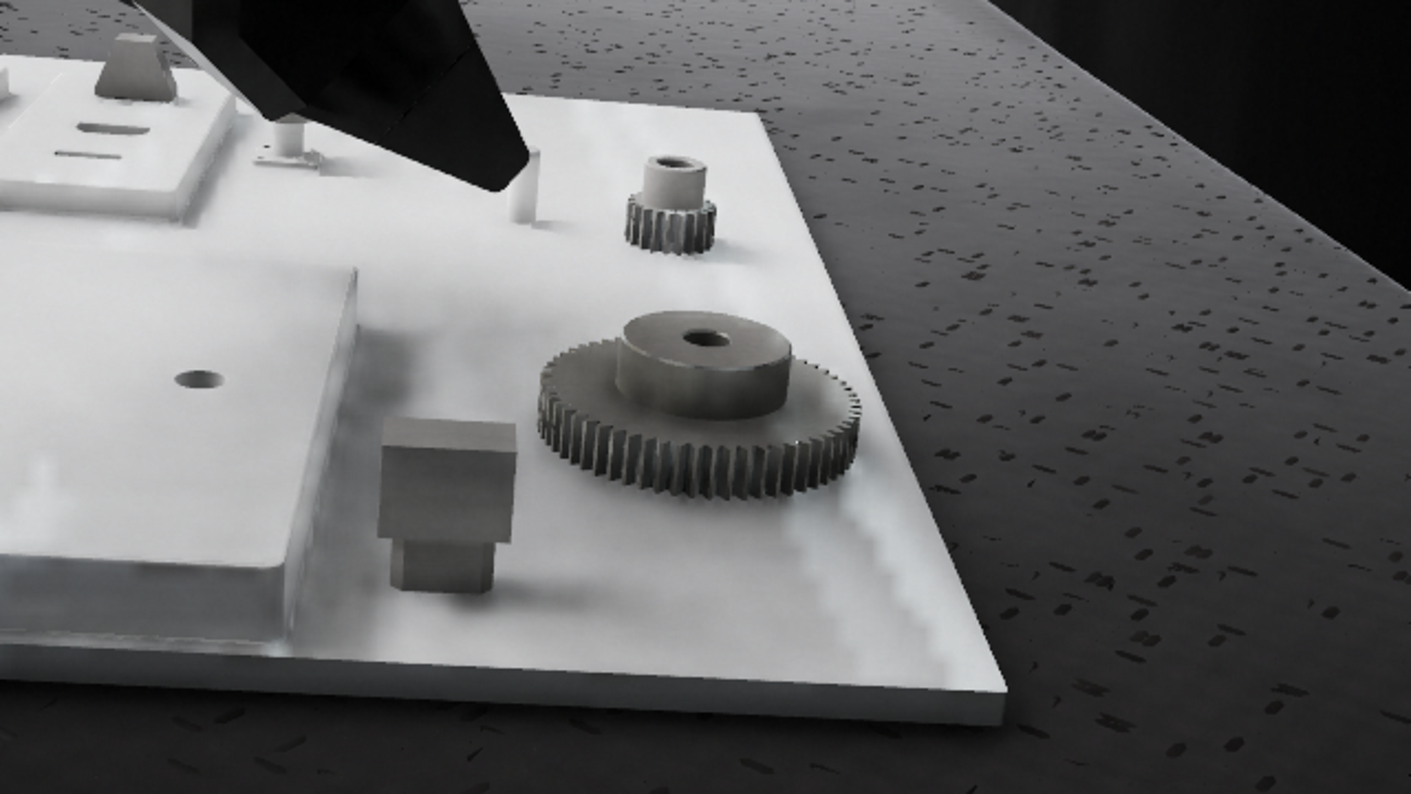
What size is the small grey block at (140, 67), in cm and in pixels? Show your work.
Physical size ~ 1.8 cm
Edges: (104, 64), (171, 70)
Size in the image = sqrt((171 - 104)**2 + (70 - 64)**2) = 67 px
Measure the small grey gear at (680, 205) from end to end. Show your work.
Physical size ~ 2.2 cm
Edges: (628, 201), (716, 209)
Size in the image = sqrt((716 - 628)**2 + (209 - 201)**2) = 88 px
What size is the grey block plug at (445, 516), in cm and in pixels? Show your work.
Physical size ~ 2.8 cm
Edges: (442, 593), (450, 419)
Size in the image = sqrt((450 - 442)**2 + (593 - 419)**2) = 174 px
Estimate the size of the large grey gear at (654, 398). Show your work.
Physical size ~ 6.1 cm
Edges: (540, 386), (859, 422)
Size in the image = sqrt((859 - 540)**2 + (422 - 386)**2) = 321 px
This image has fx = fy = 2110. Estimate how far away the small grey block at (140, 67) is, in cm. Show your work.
Depth = focal length * physical size / size in the image = 2110 * 1.8 / 67 = 56.7 cm
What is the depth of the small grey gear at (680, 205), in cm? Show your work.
Depth = focal length * physical size / size in the image = 2110 * 2.2 / 88 = 52.8 cm
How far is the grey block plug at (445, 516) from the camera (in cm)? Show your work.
Depth = focal length * physical size / size in the image = 2110 * 2.8 / 174 = 34.0 cm
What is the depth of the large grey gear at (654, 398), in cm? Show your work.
Depth = focal length * physical size / size in the image = 2110 * 6.1 / 321 = 40.1 cm
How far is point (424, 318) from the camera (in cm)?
46.4
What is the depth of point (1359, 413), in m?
0.480
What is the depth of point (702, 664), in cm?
32.5
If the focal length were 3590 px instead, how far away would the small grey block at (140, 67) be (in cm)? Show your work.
Depth = focal length * physical size / size in the image = 3590 * 1.8 / 67 = 96.4 cm
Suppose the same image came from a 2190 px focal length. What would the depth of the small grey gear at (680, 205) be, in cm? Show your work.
Depth = focal length * physical size / size in the image = 2190 * 2.2 / 88 = 54.8 cm
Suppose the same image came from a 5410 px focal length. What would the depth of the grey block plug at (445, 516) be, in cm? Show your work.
Depth = focal length * physical size / size in the image = 5410 * 2.8 / 174 = 87.1 cm
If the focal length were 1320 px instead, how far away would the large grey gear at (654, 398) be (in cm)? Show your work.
Depth = focal length * physical size / size in the image = 1320 * 6.1 / 321 = 25.1 cm
